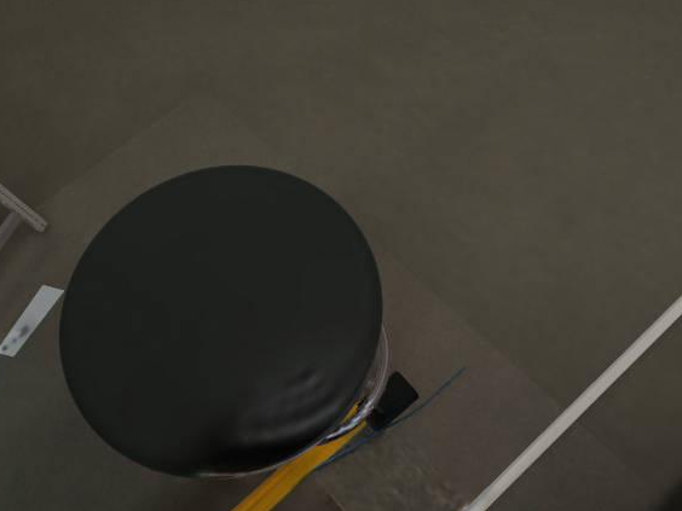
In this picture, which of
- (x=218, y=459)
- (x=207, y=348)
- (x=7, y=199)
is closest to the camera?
(x=218, y=459)

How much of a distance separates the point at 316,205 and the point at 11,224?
0.85 meters

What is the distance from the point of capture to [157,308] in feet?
1.43

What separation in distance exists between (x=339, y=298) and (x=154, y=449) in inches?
7.89

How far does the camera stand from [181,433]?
0.39 metres

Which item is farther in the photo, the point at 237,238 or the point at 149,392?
the point at 237,238

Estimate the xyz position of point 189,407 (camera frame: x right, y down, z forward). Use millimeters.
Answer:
(-127, 128, 398)

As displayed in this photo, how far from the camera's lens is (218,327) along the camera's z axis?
1.392ft

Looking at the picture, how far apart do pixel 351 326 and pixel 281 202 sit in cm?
14.5

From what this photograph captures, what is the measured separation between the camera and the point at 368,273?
17.73 inches

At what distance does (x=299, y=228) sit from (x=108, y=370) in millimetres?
214

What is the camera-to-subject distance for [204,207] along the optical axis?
48.1 cm

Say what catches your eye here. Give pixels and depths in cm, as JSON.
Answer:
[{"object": "round stool", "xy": [266, 265], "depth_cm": 44.8}]

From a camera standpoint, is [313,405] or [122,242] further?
[122,242]

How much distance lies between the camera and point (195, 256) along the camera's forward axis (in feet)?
1.50

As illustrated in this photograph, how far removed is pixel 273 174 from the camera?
0.50m

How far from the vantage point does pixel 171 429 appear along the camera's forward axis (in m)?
0.39

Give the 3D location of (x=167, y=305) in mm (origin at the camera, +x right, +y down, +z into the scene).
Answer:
(-158, 45, 436)
